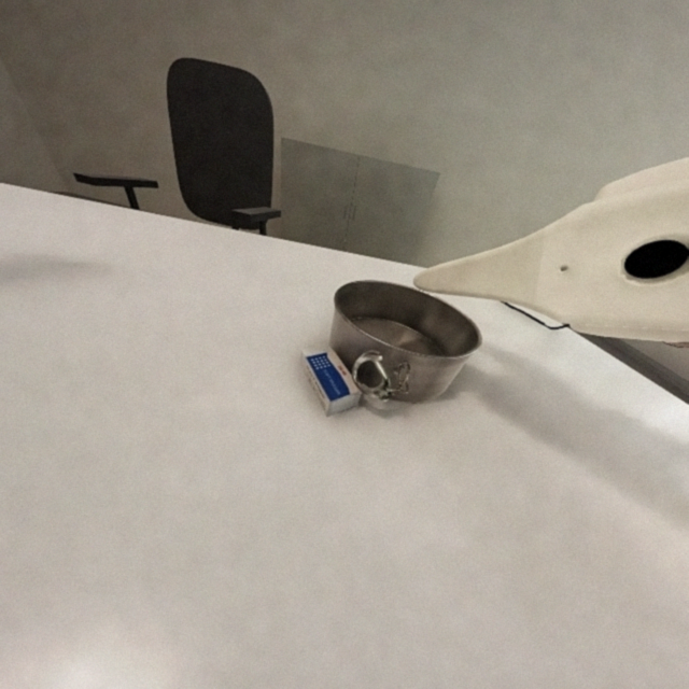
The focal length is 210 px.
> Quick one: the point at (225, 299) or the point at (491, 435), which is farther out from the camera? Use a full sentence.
When the point at (491, 435) and the point at (225, 299) are compared by camera distance, the farther is the point at (225, 299).
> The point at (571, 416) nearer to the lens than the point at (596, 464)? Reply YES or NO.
NO
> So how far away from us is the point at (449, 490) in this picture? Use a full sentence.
The camera is separated from the point at (449, 490) by 75 mm.
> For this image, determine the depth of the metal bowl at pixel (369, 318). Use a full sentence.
The camera depth at the metal bowl at pixel (369, 318) is 158 mm.
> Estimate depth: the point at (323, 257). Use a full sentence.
As far as I can tell, the point at (323, 257) is 276 mm from the camera.
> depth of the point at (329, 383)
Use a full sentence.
The range from the camera to the point at (329, 383) is 89 mm.
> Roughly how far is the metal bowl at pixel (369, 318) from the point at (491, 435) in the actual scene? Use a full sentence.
The straight-line distance between the metal bowl at pixel (369, 318) and the point at (491, 435) is 101 mm.
